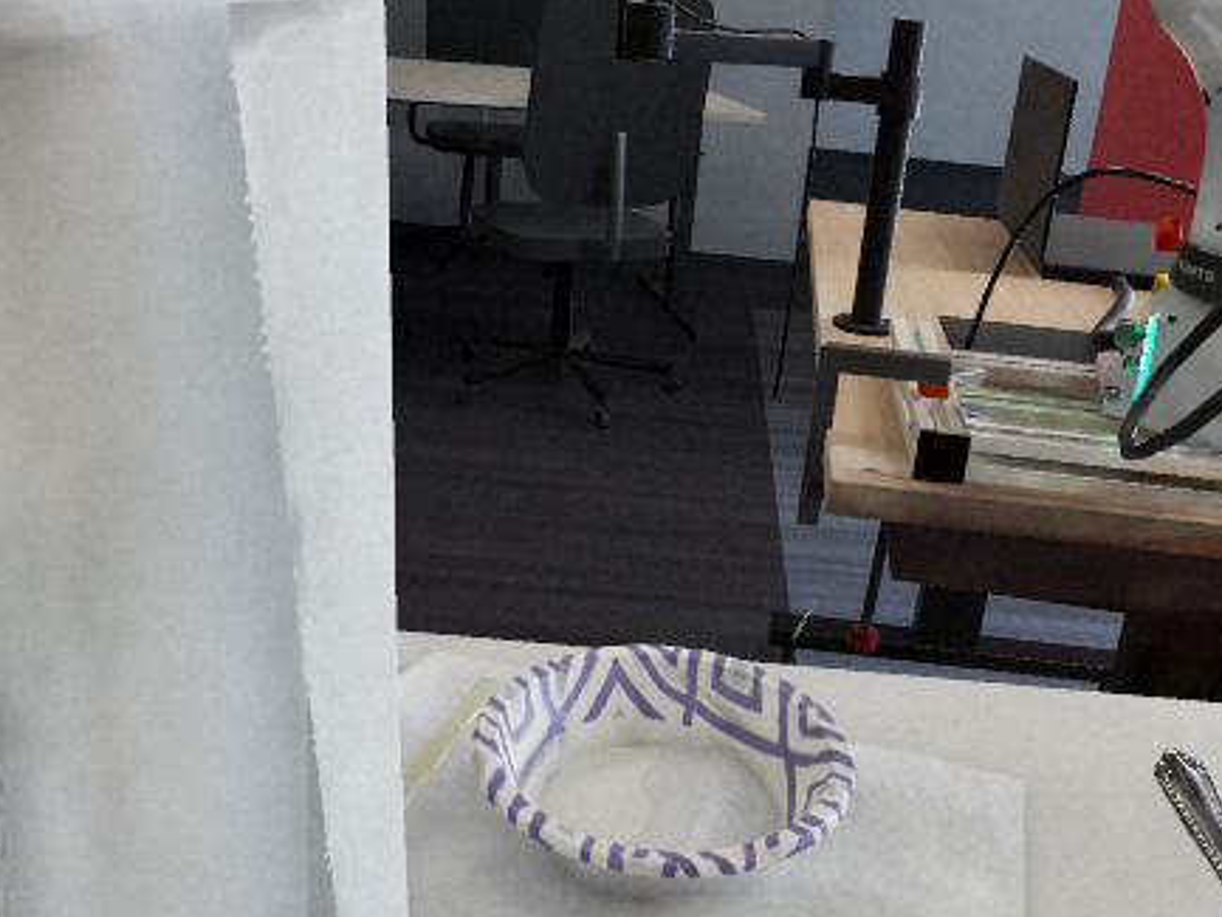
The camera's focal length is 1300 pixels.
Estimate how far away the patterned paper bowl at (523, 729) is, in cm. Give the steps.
Physical span ≈ 14.6 cm
Opposite edges: (474, 771), (857, 771)
Span in the image = 857 - 474 = 383 px
Distance from the camera = focal length · physical span / span in the image = 1300 · 14.6 / 383 = 49.6 cm
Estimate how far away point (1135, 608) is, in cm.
99.1
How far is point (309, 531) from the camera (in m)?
0.24
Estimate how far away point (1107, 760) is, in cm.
60.0
